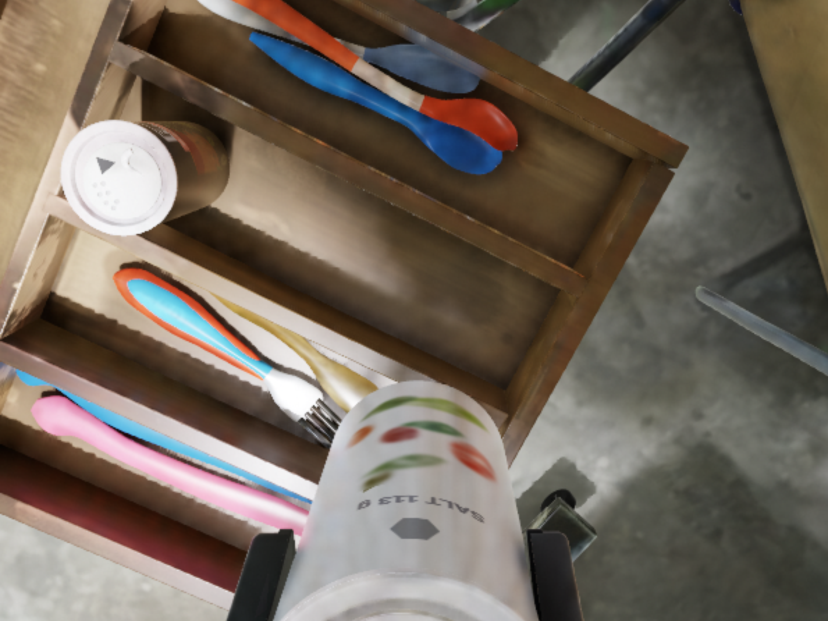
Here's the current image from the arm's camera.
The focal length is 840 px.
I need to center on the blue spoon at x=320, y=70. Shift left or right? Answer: Left!
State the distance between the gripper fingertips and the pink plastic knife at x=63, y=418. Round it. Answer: My estimate: 13 inches.
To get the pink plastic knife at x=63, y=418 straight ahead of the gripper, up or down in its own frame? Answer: Move down.
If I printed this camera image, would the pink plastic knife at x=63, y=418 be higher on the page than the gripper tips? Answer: Yes.
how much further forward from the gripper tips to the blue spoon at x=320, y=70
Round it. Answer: Looks like 11 inches.
